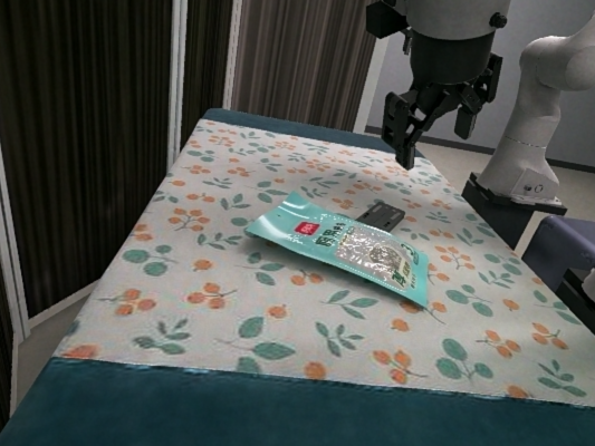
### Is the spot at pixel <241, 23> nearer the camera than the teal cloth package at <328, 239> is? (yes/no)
No

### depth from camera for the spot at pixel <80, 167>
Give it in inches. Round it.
49

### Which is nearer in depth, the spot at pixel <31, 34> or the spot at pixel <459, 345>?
spot at pixel <459, 345>

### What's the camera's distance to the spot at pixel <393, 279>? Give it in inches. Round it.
23

